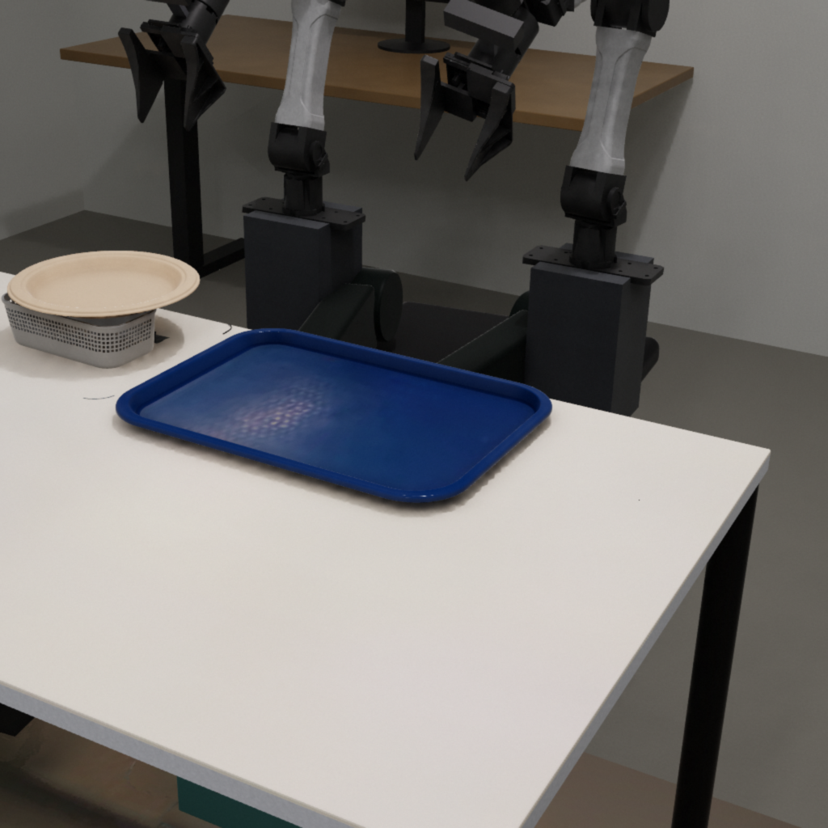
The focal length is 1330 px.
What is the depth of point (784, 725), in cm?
216.5
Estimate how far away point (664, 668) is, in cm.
230.1
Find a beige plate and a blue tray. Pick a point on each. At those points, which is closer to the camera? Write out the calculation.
Beige plate: pixel (107, 283), depth: about 164.2 cm
Blue tray: pixel (411, 411), depth: about 145.8 cm
Comparison: 145.8 < 164.2
Closer: blue tray
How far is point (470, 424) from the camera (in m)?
1.430
